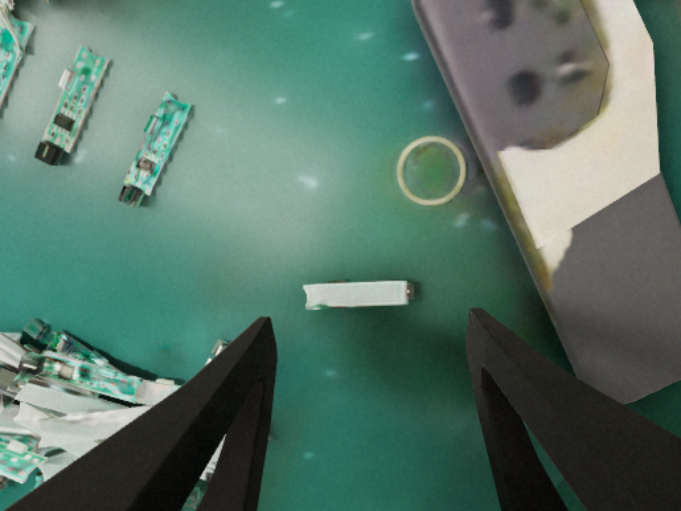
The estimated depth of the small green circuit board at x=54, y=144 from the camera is 5.2 inches.
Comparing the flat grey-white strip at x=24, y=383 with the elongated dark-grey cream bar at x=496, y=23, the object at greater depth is the flat grey-white strip.
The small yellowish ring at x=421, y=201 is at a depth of 5.2 inches.
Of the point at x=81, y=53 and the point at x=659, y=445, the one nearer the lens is the point at x=659, y=445.
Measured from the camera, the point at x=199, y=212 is 5.4 inches away.
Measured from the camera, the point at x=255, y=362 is 3.7 inches away.
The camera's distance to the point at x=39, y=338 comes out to 5.8 inches.
